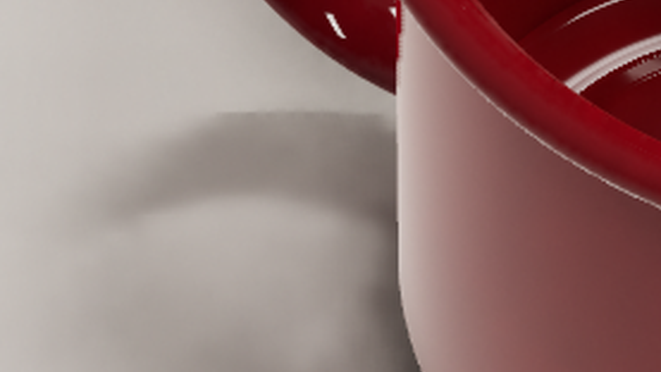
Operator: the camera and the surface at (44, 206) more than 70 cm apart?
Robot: No.
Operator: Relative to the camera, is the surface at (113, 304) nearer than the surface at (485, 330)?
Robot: No.
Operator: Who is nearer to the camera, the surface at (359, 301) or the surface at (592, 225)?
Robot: The surface at (592, 225).
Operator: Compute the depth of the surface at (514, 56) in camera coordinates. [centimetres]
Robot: 21.8 cm.
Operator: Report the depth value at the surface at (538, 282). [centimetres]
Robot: 24.8 cm.
